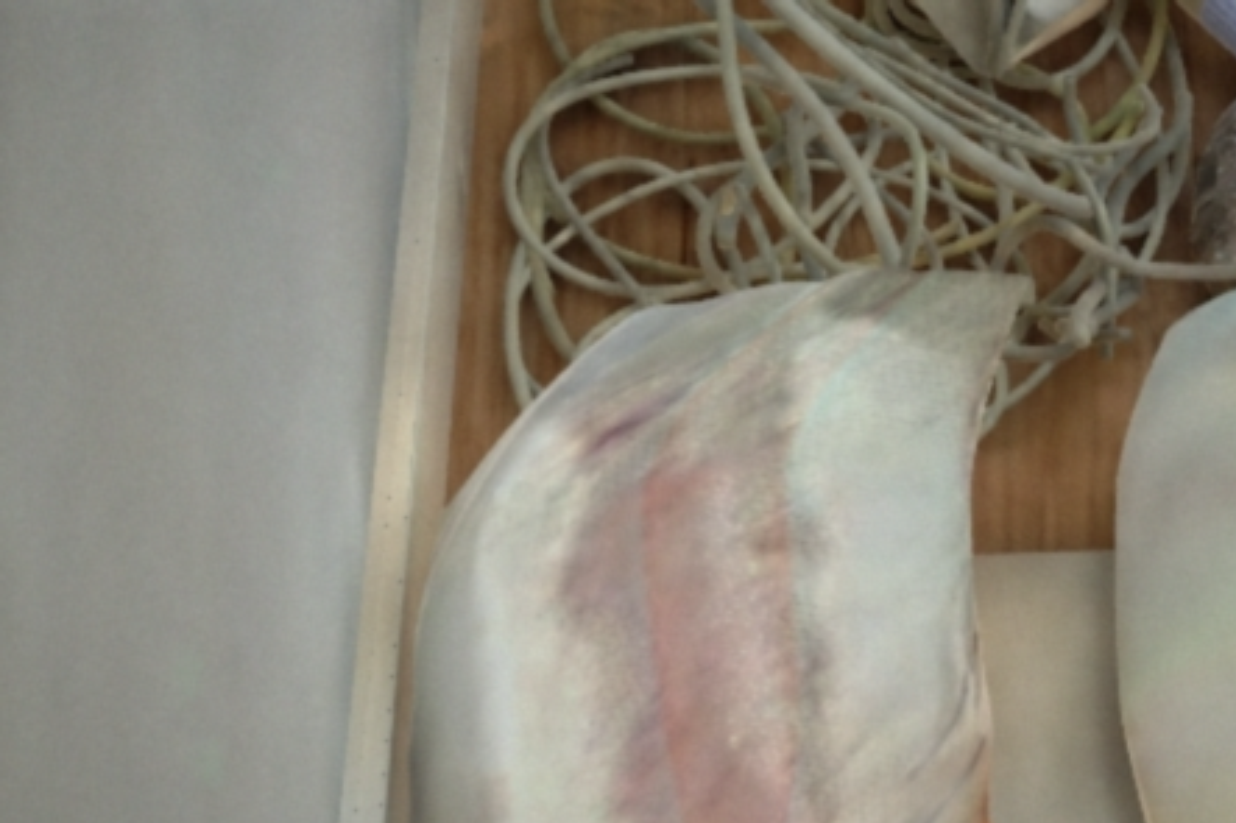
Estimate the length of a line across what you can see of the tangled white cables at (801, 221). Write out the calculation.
Real size ~ 17.1 cm
Opposite edges: (511, 221), (1165, 221)
Apparent size = 1165 - 511 = 654 px
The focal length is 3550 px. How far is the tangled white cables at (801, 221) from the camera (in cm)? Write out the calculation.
Distance = focal length * real size / apparent size = 3550 * 17.1 / 654 = 92.8 cm
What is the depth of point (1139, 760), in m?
0.76
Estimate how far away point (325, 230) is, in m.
0.74
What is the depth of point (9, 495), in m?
0.45
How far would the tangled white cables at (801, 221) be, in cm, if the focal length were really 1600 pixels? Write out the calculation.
Distance = focal length * real size / apparent size = 1600 * 17.1 / 654 = 41.8 cm
